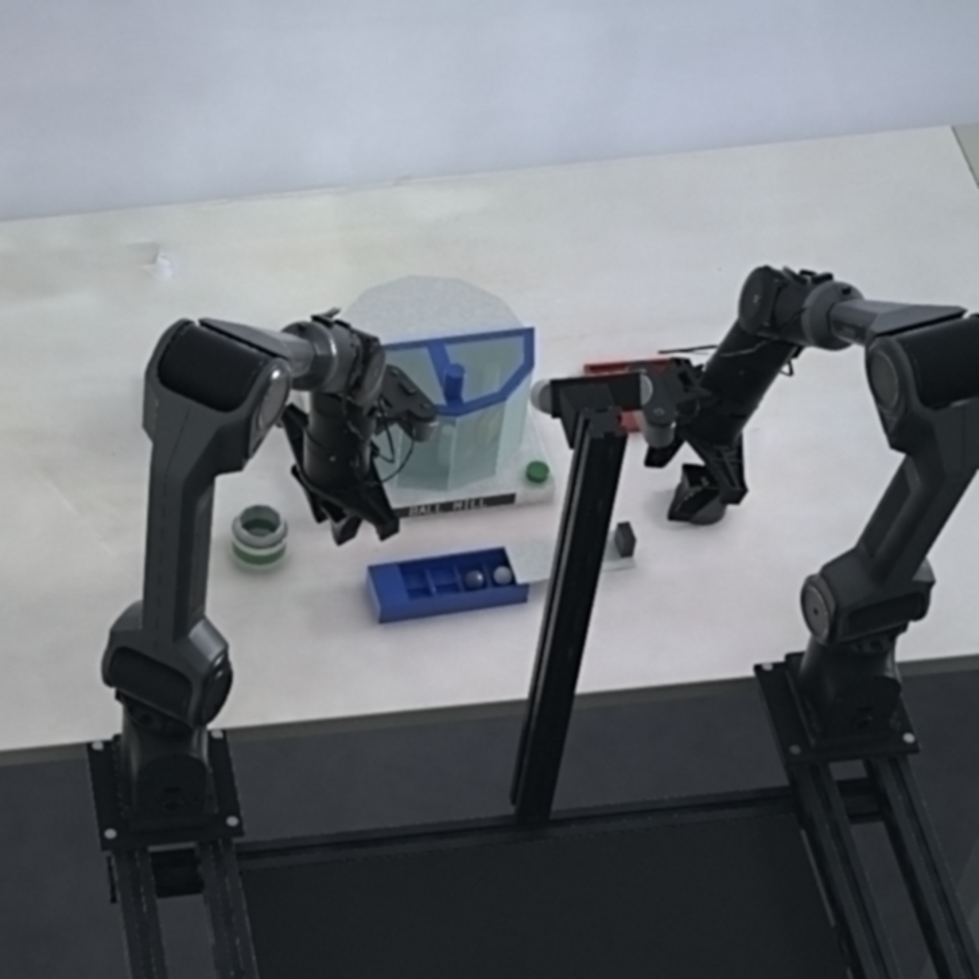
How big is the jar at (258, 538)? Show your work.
True size ~ 6.3 cm
Edges: (256, 572), (261, 503)
Size in pixels = sqrt((261 - 256)**2 + (572 - 503)**2) = 69 px
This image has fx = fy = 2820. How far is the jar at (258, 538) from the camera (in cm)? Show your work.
Depth = focal length * true size / size in pixels = 2820 * 6.3 / 69 = 257.5 cm
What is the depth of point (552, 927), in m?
2.383
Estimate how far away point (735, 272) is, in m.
2.883
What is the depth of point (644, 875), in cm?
242.0
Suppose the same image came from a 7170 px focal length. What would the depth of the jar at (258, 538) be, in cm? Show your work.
Depth = focal length * true size / size in pixels = 7170 * 6.3 / 69 = 654.7 cm
